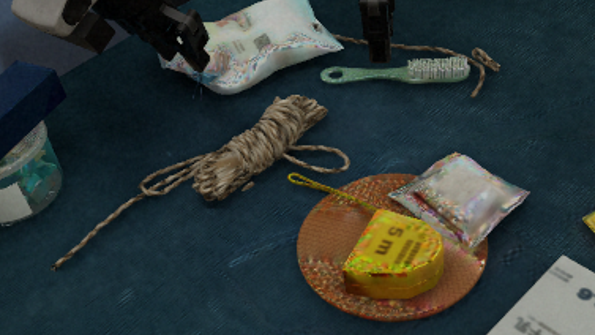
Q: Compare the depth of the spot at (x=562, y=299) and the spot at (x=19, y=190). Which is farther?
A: spot at (x=19, y=190)
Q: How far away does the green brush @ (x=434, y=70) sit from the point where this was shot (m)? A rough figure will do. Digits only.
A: 0.79
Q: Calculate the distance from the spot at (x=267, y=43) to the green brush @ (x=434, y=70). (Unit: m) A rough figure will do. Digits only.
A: 0.19
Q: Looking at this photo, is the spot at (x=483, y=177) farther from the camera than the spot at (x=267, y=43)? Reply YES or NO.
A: NO.
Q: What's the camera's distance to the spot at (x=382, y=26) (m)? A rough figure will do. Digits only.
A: 0.70
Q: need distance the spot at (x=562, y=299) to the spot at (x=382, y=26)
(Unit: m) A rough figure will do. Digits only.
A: 0.30
